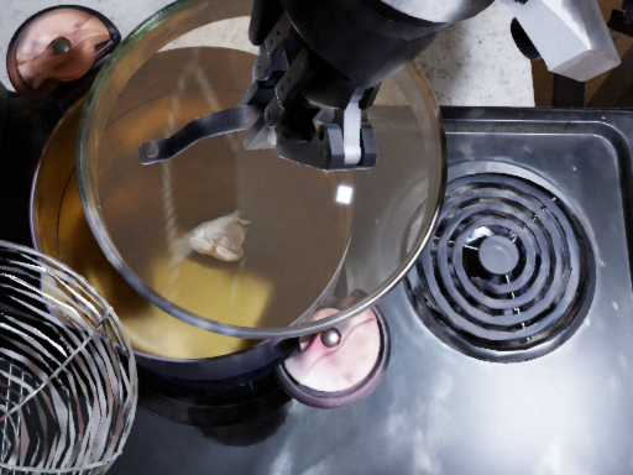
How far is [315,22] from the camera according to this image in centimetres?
35.9

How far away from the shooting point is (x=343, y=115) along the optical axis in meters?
0.399

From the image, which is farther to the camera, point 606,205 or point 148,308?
point 606,205

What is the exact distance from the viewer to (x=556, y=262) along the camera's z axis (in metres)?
0.720

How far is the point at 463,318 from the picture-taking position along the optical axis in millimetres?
703

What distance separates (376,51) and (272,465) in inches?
15.99

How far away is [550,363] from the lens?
0.699m

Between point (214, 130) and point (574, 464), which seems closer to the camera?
point (214, 130)

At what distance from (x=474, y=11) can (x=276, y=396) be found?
42.5 centimetres

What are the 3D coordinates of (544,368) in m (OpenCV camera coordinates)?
(0.191, 0.109, 0.698)

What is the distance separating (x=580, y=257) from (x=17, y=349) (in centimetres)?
48.6

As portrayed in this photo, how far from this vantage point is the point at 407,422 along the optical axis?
68.0 centimetres

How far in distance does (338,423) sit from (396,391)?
55mm

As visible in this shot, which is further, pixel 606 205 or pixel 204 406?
pixel 606 205

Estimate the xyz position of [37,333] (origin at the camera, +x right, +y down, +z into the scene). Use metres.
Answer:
(-0.125, 0.043, 0.375)

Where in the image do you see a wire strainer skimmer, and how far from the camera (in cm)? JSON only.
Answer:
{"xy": [94, 449], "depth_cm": 40.1}

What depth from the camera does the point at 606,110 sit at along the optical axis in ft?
2.493

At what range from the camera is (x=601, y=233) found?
735 mm
